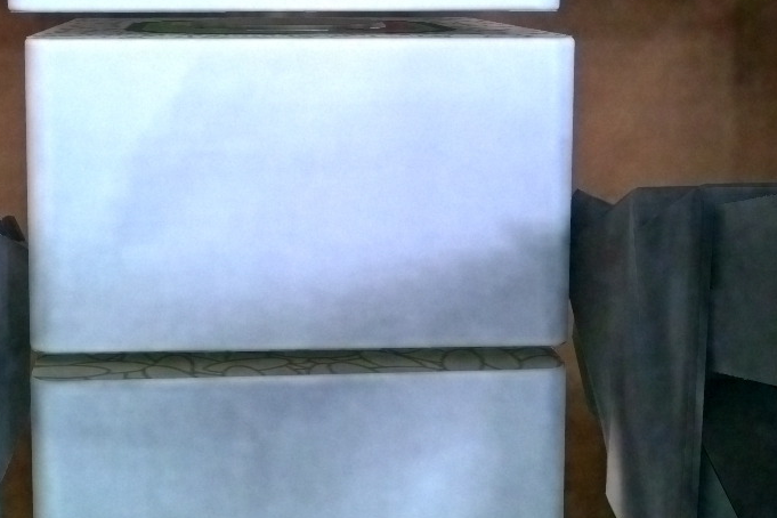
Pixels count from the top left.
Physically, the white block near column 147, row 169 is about 3.7 centimeters in length.
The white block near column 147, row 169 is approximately 2.5 centimeters in width.
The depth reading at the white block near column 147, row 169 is 8.5 centimeters.
